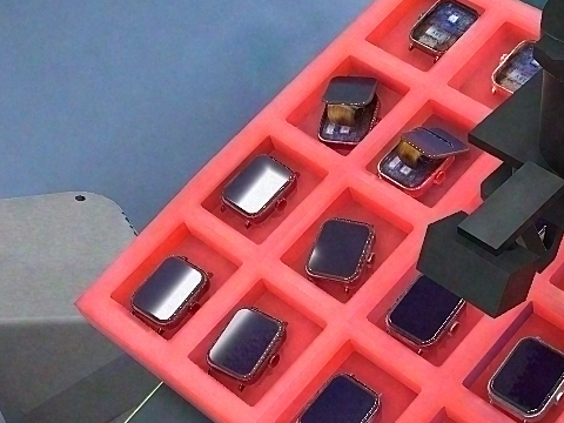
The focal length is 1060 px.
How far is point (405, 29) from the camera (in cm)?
73.3
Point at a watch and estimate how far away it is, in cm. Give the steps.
Location: (403, 168)
Edge pixels: (397, 142), (445, 177)
Span in the image = √((445 − 397)² + (177 − 142)²) = 59 px
Physical span ≈ 3.7 cm
Distance from the camera = focal length × physical span / span in the image = 1060 × 3.7 / 59 = 66.5 cm
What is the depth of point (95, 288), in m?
0.653
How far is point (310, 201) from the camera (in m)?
0.659
